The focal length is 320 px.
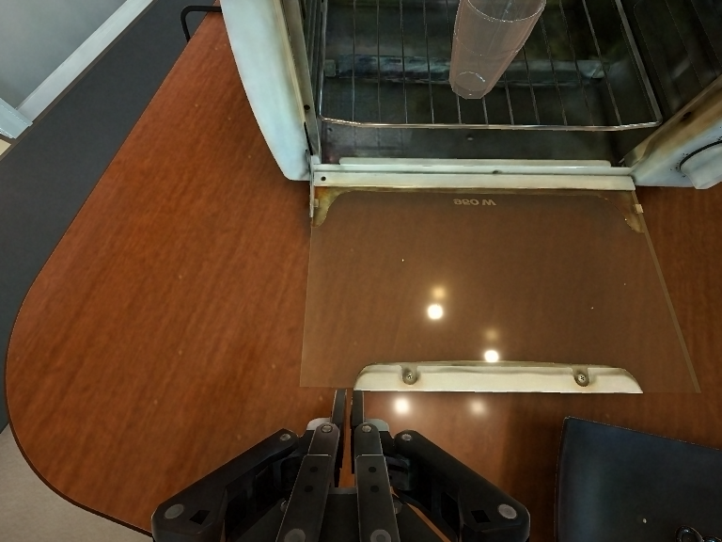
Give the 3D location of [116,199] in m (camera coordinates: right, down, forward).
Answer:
(-0.232, -0.067, 0.302)

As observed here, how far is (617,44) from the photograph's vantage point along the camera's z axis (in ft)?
0.945

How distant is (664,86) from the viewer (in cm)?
24.1

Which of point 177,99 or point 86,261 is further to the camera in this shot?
point 177,99

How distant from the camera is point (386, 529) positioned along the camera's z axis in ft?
0.316

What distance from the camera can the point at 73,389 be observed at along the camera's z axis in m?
0.251

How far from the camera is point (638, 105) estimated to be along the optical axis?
0.266m

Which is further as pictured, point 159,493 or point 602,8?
point 602,8

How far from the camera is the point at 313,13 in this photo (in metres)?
0.222

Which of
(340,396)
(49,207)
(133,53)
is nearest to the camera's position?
(340,396)

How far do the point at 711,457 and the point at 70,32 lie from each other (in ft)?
6.783

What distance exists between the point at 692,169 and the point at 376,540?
336 mm

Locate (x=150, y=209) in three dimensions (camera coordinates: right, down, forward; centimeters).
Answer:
(-19.7, -5.8, 29.9)

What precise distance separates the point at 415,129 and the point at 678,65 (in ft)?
0.629

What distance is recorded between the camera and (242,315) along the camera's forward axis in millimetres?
269

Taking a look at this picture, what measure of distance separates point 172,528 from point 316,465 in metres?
0.048

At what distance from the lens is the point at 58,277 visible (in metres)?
0.279
